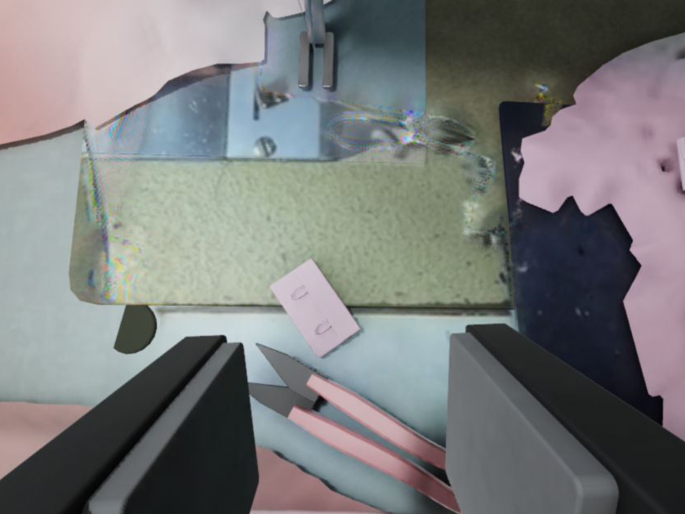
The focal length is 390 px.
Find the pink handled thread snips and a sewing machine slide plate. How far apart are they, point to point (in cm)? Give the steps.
Pink handled thread snips: at (298, 384), depth ~ 14.1 cm
Sewing machine slide plate: at (175, 125), depth ~ 15.8 cm
Difference across the image ~ 11.5 cm
Depth difference = 15.8 - 14.1 = 1.7 cm
Distance = sqrt(difference across the image**2 + depth difference**2) = sqrt(11.5**2 + 1.7**2) = 11.6 cm
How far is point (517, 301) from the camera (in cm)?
14.9
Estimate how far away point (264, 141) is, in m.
0.158
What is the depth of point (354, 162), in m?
0.158
